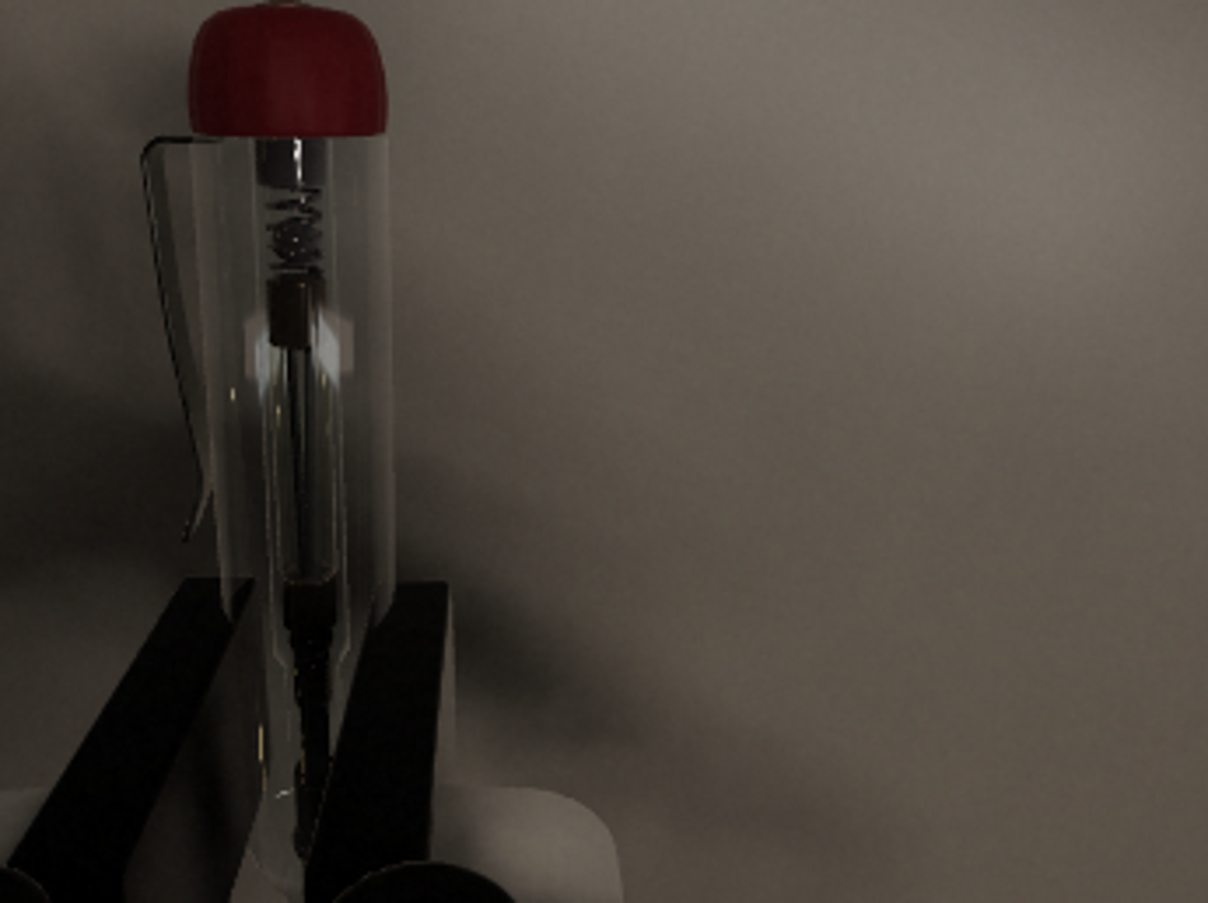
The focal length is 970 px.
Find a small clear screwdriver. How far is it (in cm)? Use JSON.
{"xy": [288, 166], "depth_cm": 6.9}
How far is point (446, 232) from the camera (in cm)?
13.0
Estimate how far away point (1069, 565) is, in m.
0.143
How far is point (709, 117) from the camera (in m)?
0.126
